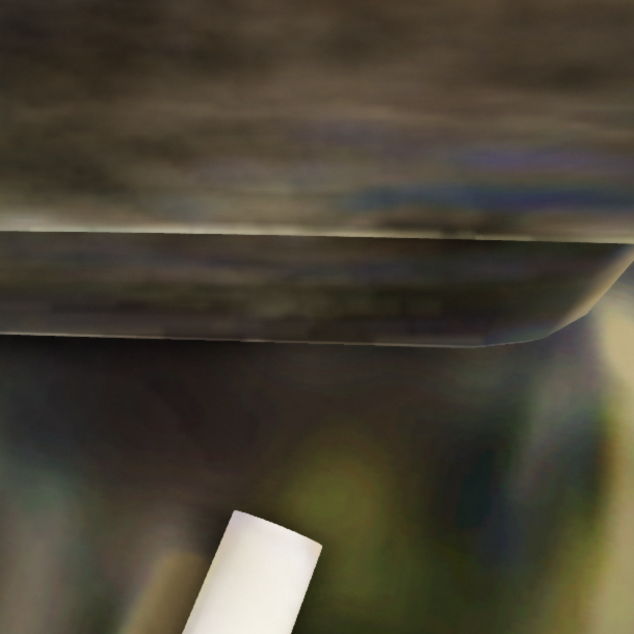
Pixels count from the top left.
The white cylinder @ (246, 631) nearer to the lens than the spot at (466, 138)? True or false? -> False
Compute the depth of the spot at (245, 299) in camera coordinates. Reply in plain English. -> The camera is separated from the spot at (245, 299) by 12.4cm.
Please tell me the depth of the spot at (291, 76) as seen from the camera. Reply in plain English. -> From the look of it, the spot at (291, 76) is 6.6cm from the camera.
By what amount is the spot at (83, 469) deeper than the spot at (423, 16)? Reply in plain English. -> Measured from the camera, the spot at (83, 469) sits behind the spot at (423, 16) by 8.8cm.
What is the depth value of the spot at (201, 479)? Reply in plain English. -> In camera coordinates, the spot at (201, 479) has a depth of 14.8cm.
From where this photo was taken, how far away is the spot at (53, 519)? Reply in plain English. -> The spot at (53, 519) is at a depth of 14.5cm.
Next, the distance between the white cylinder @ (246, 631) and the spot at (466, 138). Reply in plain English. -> The white cylinder @ (246, 631) and the spot at (466, 138) sit about 8.6cm from each other.
